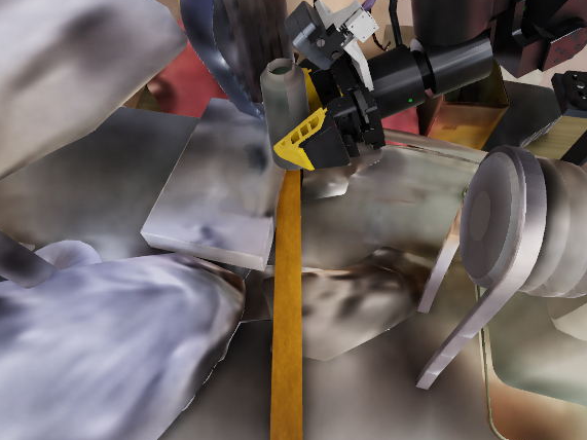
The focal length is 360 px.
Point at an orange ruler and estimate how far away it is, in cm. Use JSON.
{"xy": [291, 435], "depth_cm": 27.8}
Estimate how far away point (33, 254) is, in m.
0.319
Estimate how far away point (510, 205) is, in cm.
17.8
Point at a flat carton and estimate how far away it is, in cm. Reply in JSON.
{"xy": [232, 209], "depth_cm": 37.1}
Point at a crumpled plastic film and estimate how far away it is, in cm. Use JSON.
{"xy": [178, 316], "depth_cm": 29.3}
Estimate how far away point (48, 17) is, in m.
0.294
